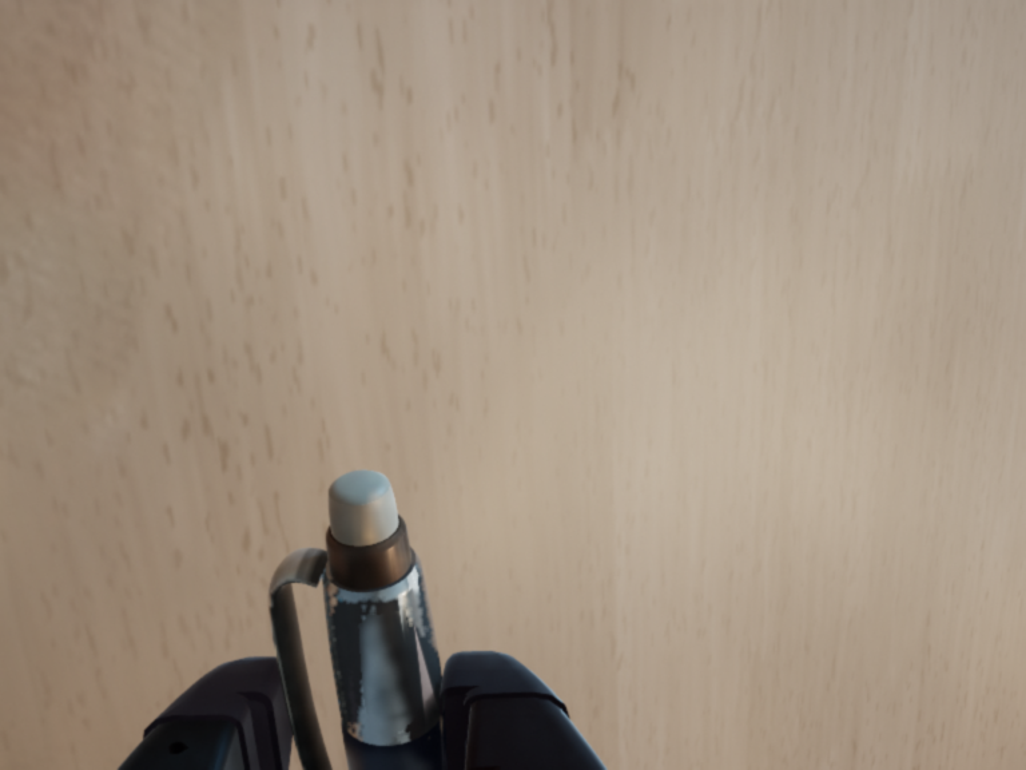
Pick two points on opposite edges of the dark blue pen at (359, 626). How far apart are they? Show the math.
Actual size ≈ 1.5 cm
Edge pixels: (272, 641), (432, 614)
Size in pixels = √((432 - 272)² + (641 - 614)²) = 162 px
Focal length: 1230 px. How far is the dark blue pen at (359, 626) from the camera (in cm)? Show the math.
Depth = focal length · actual size / size in pixels = 1230 · 1.5 / 162 = 11.4 cm
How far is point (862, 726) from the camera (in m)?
0.377
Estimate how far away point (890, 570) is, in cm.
36.0
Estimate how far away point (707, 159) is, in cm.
27.9
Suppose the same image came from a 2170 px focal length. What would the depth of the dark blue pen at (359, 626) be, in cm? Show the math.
Depth = focal length · actual size / size in pixels = 2170 · 1.5 / 162 = 20.1 cm
